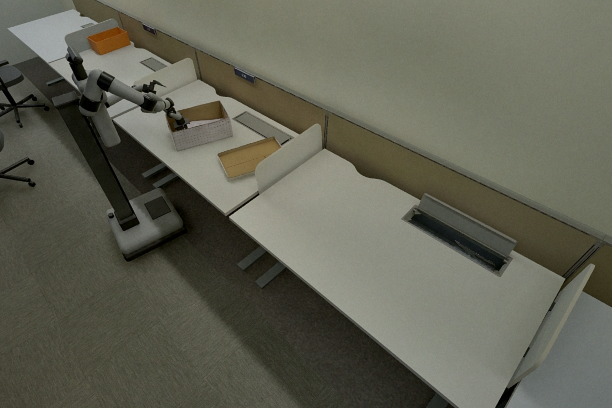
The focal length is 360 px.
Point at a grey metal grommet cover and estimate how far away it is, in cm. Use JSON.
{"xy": [259, 127], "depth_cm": 248.5}
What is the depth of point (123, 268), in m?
2.62
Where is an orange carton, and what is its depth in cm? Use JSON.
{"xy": [119, 39], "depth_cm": 352.8}
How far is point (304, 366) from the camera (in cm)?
206.9
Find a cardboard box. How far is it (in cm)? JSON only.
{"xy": [225, 127], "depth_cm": 235.8}
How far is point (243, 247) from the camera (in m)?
2.69
